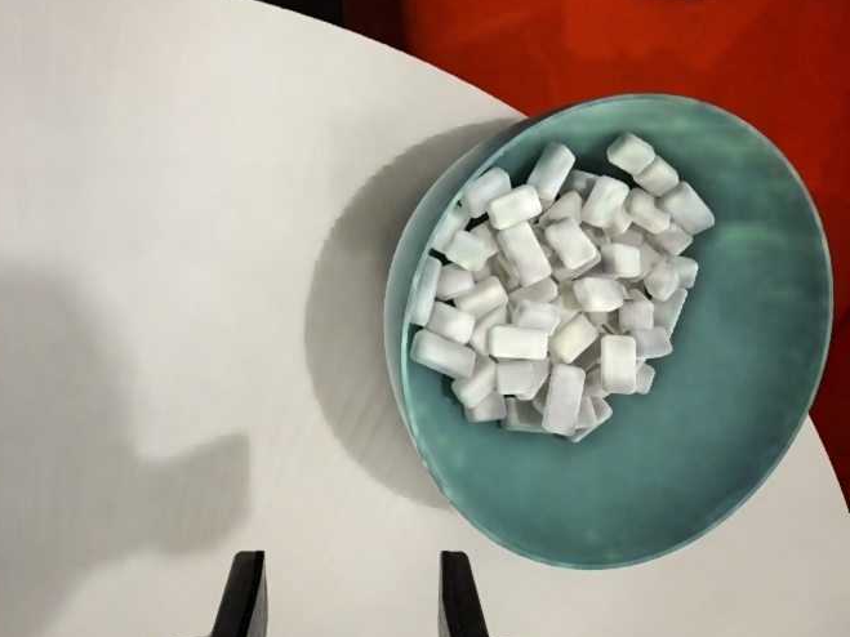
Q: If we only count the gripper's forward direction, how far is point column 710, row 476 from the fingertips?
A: About 4.3 inches
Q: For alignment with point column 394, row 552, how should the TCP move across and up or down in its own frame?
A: Right by 0.7 inches; down by 3.1 inches
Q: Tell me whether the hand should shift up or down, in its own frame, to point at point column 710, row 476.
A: Down
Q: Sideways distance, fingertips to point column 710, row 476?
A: Right by 5.5 inches
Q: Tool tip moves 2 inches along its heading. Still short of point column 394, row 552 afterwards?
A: Yes
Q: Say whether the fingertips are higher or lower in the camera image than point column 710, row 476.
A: Lower
